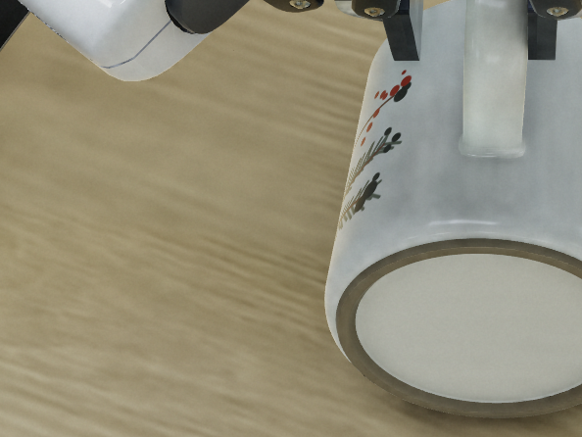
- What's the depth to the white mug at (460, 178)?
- I'd estimate 36.7 cm.
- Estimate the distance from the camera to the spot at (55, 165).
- About 52.5 cm.
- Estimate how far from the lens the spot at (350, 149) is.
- About 50.7 cm.
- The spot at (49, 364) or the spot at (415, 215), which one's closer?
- It looks like the spot at (415, 215) is nearer.
